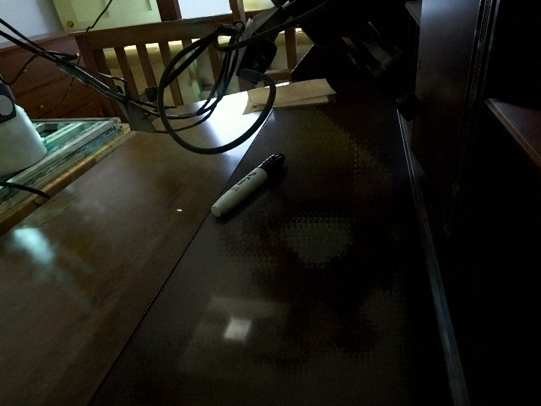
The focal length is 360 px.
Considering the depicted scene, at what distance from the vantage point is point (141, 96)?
304mm

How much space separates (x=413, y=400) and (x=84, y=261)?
1.112 ft

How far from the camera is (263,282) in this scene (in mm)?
304

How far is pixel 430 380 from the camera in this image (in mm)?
216

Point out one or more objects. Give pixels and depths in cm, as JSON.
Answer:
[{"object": "brown paper", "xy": [289, 94], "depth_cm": 74.1}]

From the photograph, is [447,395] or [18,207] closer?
[447,395]

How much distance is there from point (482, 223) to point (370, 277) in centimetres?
9.3

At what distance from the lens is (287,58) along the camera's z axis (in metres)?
1.323

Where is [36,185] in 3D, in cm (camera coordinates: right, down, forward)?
(-43.4, -3.2, 67.0)

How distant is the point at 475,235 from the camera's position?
0.279 m

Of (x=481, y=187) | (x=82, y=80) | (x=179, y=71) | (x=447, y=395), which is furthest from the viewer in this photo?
(x=82, y=80)

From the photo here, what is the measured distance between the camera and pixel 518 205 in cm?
25.8

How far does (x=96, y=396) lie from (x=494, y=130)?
1.023 ft

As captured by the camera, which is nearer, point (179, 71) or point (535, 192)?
point (535, 192)

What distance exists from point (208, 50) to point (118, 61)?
40.8cm

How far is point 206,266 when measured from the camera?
1.084 ft

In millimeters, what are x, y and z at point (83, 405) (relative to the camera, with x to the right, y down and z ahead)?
(-121, 131, 233)

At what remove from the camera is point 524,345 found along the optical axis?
0.174m
